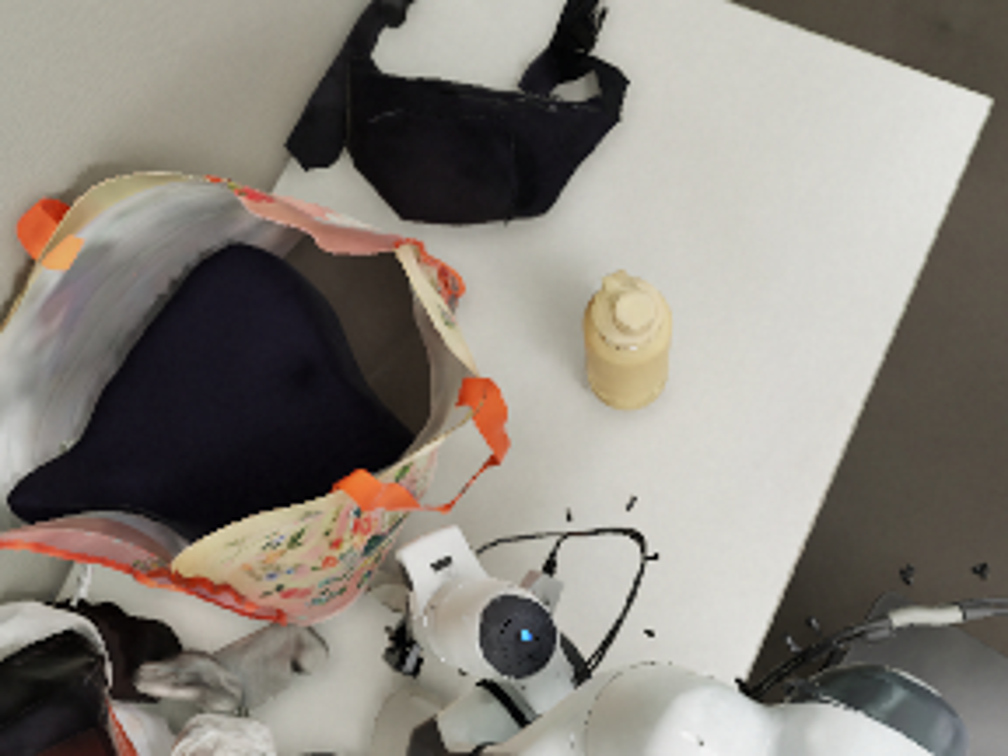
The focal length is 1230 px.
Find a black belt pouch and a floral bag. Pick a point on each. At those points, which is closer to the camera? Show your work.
Black belt pouch: at (418, 131), depth ≈ 143.5 cm
Floral bag: at (281, 554), depth ≈ 118.0 cm
Comparison: 118.0 < 143.5
Closer: floral bag
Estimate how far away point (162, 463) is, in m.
1.235
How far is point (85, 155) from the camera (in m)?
1.126
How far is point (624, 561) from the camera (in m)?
1.388
